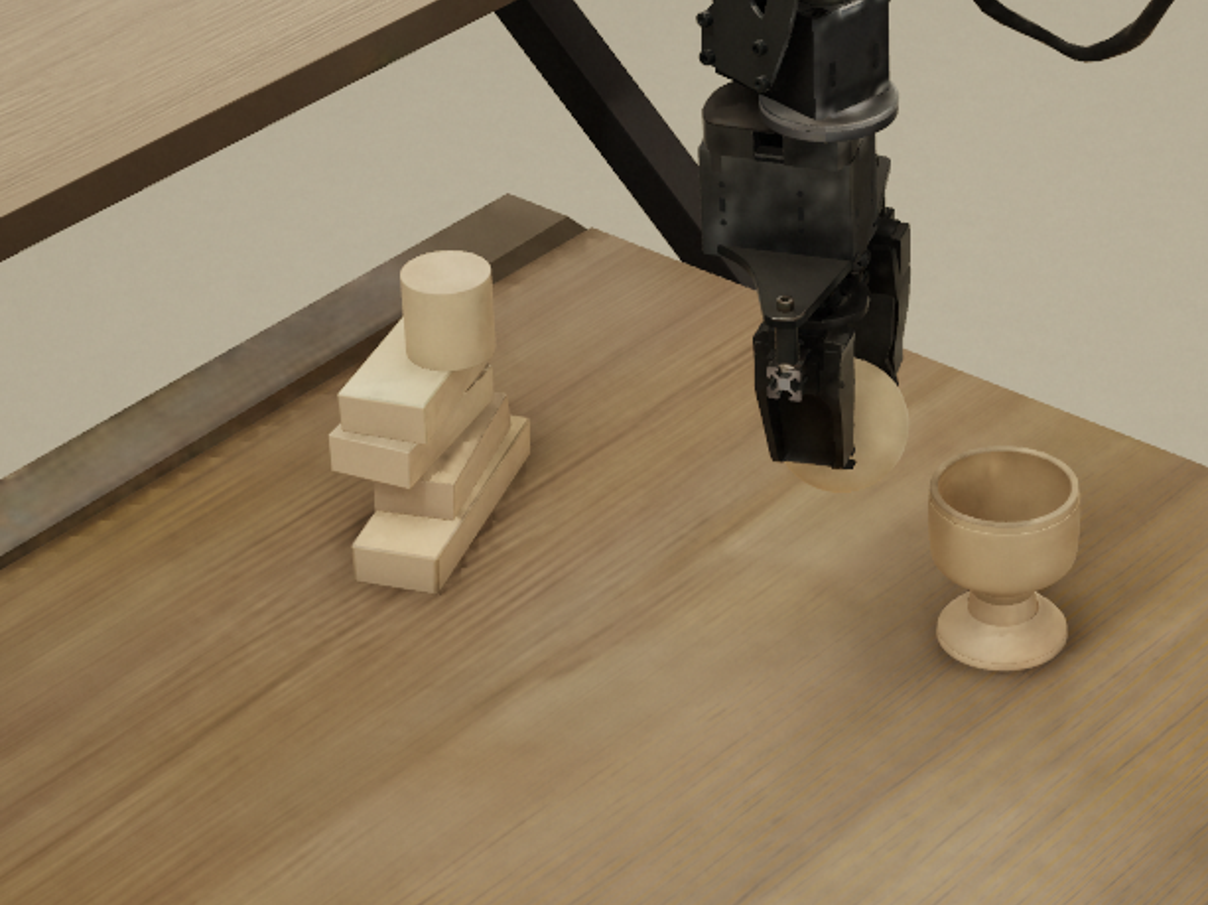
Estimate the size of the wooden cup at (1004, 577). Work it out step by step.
True size: about 7.1 cm
Edges: (1004, 446), (1004, 670)
Apparent size = 670 - 446 = 224 px
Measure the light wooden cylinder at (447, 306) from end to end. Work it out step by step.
True size: about 4.0 cm
Edges: (444, 250), (451, 370)
Apparent size = sqrt((451 - 444)^2 + (370 - 250)^2) = 120 px
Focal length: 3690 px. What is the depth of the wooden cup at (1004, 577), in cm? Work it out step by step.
Distance from the camera = focal length * true size / apparent size = 3690 * 7.1 / 224 = 117.0 cm
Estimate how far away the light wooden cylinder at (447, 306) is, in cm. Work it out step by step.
Distance from the camera = focal length * true size / apparent size = 3690 * 4.0 / 120 = 123.0 cm
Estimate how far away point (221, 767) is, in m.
1.122
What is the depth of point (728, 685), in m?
1.154
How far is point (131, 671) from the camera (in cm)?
116.7
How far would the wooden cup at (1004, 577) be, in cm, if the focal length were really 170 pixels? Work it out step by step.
Distance from the camera = focal length * true size / apparent size = 170 * 7.1 / 224 = 5.4 cm
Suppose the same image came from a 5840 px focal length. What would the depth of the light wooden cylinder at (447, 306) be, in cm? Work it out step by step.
Distance from the camera = focal length * true size / apparent size = 5840 * 4.0 / 120 = 194.7 cm
